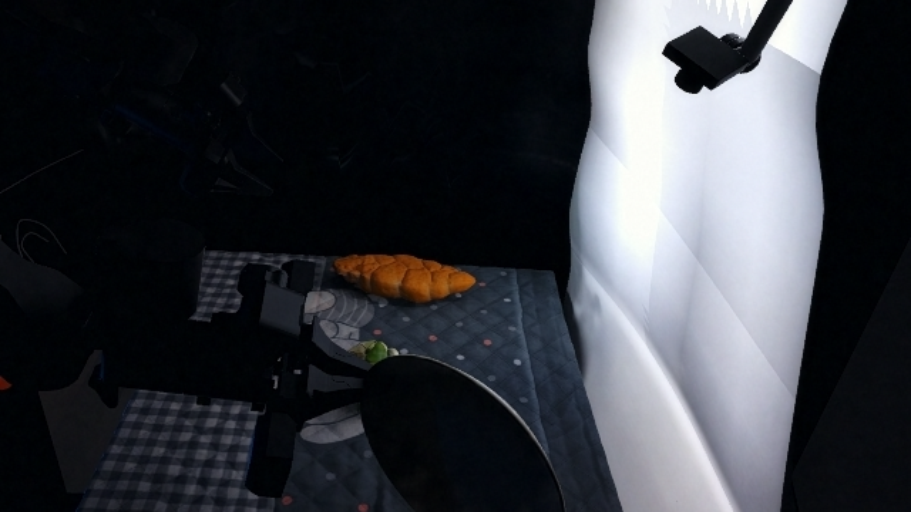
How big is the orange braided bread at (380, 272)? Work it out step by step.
Real span ≈ 18.3 cm
Edge pixels: (331, 265), (469, 287)
Apparent span = √((469 - 331)² + (287 - 265)²) = 140 px
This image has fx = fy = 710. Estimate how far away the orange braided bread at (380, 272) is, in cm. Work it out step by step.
Depth = focal length × real span / apparent span = 710 × 18.3 / 140 = 92.8 cm
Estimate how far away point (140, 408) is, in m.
0.732
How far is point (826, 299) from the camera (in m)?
0.764
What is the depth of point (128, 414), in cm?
72.4
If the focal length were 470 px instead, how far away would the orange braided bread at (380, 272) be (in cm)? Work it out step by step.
Depth = focal length × real span / apparent span = 470 × 18.3 / 140 = 61.4 cm
